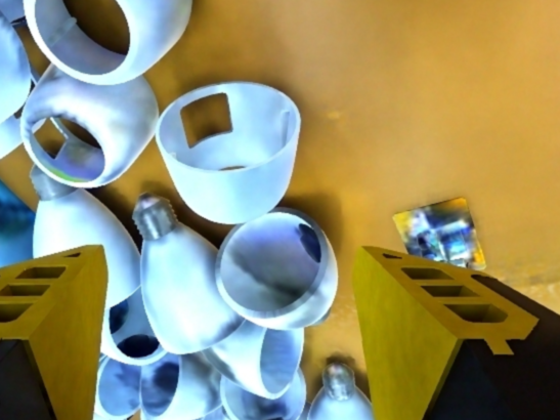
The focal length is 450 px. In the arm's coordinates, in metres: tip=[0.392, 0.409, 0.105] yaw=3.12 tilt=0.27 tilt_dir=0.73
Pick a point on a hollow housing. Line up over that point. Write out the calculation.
Hollow housing: at (242, 199)
Where the gripper would land: (268, 93)
Error right in the image ≈ -0.005 m
Error up in the image ≈ -0.023 m
Image right, in the arm's axes = (cos(yaw), sin(yaw)) = (cos(3.12), sin(3.12)) = (-1.000, 0.022)
Image up, in the arm's axes = (-sin(yaw), cos(yaw)) = (-0.022, -1.000)
Move = error right × image right + error up × image up = -0.005 × (-1.000, 0.022) + (-0.023) × (-0.022, -1.000) = (0.006, 0.023) m
Target = tip + move = (0.392, 0.409) + (0.006, 0.023) = (0.398, 0.432) m
Distance to move = √(0.006² + 0.023²) = 0.024 m
Lined up before moving (within 0.02 m)? 0.024 ≥ 0.02, so no
